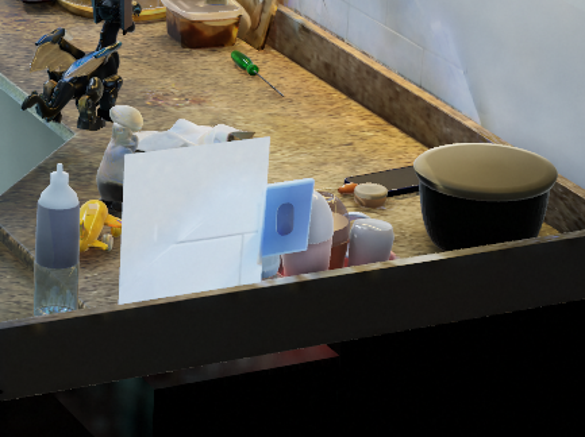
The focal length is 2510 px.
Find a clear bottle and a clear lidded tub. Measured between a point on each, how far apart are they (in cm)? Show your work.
Clear bottle: pixel (56, 238), depth ≈ 315.0 cm
Clear lidded tub: pixel (200, 37), depth ≈ 432.2 cm
Offset across the image ≈ 32.3 cm
Depth offset = 432.2 − 315.0 = 117.2 cm
Straight-line distance = √(offset across the image² + depth offset²) = √(32.3² + 117.2²) = 121.6 cm
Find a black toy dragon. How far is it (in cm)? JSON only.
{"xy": [95, 68], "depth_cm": 373.0}
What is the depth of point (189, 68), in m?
4.24
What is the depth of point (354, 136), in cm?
398.2
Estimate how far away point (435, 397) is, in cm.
344.9
